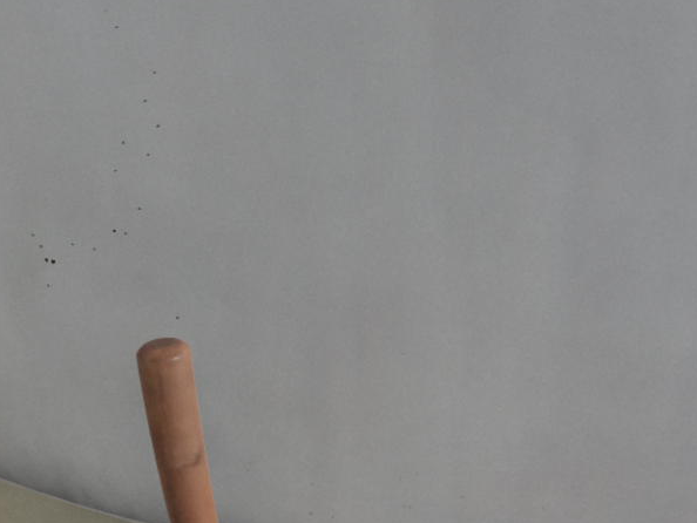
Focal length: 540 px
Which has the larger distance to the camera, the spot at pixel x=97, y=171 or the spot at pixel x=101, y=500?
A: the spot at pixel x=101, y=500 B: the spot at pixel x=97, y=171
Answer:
A
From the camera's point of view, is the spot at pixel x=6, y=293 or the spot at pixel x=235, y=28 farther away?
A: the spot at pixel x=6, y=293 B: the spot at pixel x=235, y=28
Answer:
A
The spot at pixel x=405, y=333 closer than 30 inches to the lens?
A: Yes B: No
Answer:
A
